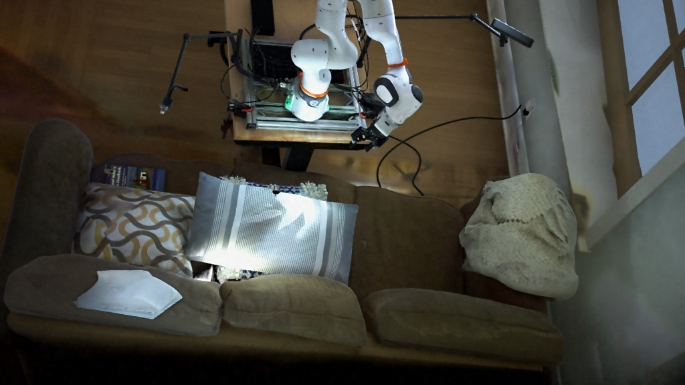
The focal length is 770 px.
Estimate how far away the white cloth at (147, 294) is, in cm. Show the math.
True size ≈ 27.6 cm
Edge pixels: (93, 286), (179, 299)
Size in pixels = sqrt((179 - 93)^2 + (299 - 286)^2) = 87 px
Distance from the camera = focal length * true size / size in pixels = 770 * 27.6 / 87 = 244.3 cm
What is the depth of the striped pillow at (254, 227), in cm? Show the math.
True size ≈ 62.6 cm
Edge pixels: (193, 215), (351, 248)
Size in pixels = sqrt((351 - 193)^2 + (248 - 215)^2) = 161 px
Distance from the camera = focal length * true size / size in pixels = 770 * 62.6 / 161 = 299.4 cm
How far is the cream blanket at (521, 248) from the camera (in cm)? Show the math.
True size ≈ 48.1 cm
Edge pixels: (509, 287), (546, 176)
Size in pixels = sqrt((546 - 509)^2 + (287 - 176)^2) = 117 px
Distance from the camera = focal length * true size / size in pixels = 770 * 48.1 / 117 = 316.6 cm
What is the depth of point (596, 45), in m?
4.11
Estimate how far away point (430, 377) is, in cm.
290.5
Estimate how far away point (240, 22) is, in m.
3.41
